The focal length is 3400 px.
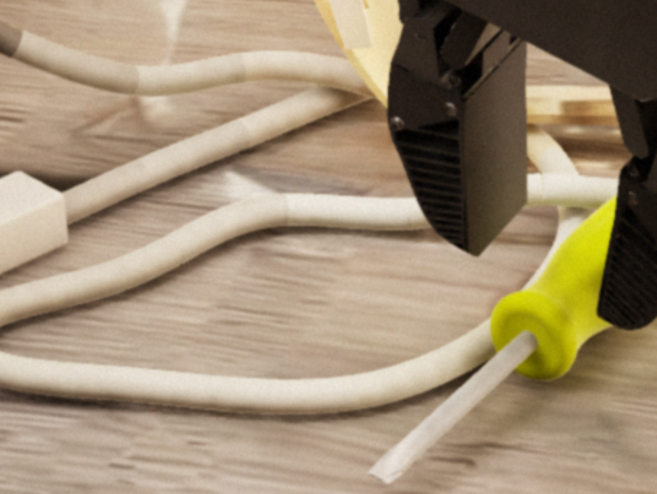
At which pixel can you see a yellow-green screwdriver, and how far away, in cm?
[544,328], 85.5 cm

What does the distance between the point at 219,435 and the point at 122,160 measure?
5.96 inches

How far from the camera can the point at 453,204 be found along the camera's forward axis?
2.786 feet

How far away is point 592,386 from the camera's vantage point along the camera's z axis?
0.864 m

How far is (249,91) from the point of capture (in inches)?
39.97

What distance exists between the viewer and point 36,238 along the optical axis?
0.928 meters

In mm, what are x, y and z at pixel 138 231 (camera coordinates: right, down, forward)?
(-53, -4, 945)

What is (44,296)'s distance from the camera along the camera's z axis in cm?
90.1

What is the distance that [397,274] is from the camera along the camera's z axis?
3.010 ft

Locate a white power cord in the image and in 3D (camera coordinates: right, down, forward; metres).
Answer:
(29,226), at (-0.081, -0.006, 0.925)

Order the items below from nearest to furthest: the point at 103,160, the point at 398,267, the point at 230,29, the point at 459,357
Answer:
the point at 459,357, the point at 398,267, the point at 103,160, the point at 230,29

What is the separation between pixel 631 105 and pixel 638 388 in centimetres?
10.6

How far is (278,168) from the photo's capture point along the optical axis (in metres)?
0.973

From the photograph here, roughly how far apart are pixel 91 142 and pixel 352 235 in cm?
9.7

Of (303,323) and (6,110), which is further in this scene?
(6,110)

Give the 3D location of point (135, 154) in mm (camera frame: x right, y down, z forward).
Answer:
(-56, -27, 984)

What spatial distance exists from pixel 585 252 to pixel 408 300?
0.056 meters

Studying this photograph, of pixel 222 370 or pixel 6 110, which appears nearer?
pixel 222 370

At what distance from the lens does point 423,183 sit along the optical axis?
2.802 ft
